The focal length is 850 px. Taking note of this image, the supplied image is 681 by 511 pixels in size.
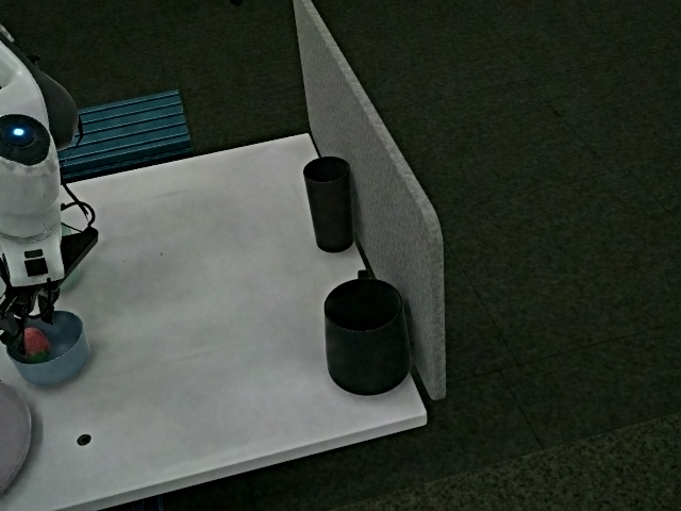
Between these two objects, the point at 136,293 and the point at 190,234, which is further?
the point at 190,234

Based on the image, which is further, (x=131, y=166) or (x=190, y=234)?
(x=131, y=166)

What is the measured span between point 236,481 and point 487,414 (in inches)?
22.14

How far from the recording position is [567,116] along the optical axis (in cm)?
275.2

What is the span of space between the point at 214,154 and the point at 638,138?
4.938ft

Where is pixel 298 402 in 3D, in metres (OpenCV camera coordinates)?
(-0.059, 0.206, 1.179)

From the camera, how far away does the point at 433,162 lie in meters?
2.62

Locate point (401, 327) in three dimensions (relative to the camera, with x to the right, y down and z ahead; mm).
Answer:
(82, 96, 1133)

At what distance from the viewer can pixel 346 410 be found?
3.810ft

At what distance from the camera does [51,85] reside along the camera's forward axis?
1.08m

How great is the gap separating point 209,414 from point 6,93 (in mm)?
499

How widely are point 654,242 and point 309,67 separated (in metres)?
1.18

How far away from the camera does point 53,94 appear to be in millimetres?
1072

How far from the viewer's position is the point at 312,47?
1445mm

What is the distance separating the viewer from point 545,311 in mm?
2084

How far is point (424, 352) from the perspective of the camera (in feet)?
3.71

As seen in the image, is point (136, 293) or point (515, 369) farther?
point (515, 369)
